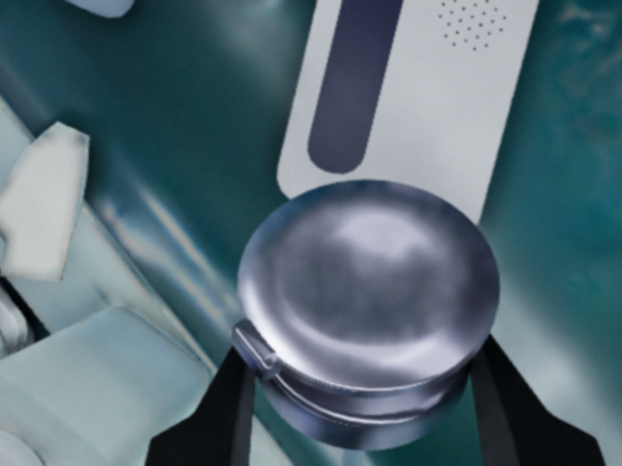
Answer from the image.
Let me know the depth of the white rail @ [61, 305]. [centimetres] Roughly is fine. Just the number.
30
How far would I have to move to get from the silver cap @ [316, 294] to the white paper scrap @ [56, 174] in a straight line? [centimetres] Roughly is fine. Just the number.
21
Am I right that the spot at [532, 98] is closer to the camera than the silver cap @ [316, 294], or not? Reply YES or NO.
NO
How far away does the white paper scrap @ [56, 174] sit from the point where this was shot? [centimetres] Roughly is fine. Just the number.
29
What is the distance between the camera and the spot at [217, 48]? [centimetres] Roughly is fine. Just the number.
29
Straight-line distance, the spot at [257, 249] to the white rail @ [61, 305]? [centimetres] Roughly is fine. Just the number.
20
Can you tell how far the spot at [257, 249] is from the camera? [centimetres] Roughly is fine. Just the number.
12
What distance separates the spot at [190, 326] from the camera? [centimetres] Roughly is fine. Just the number.
30
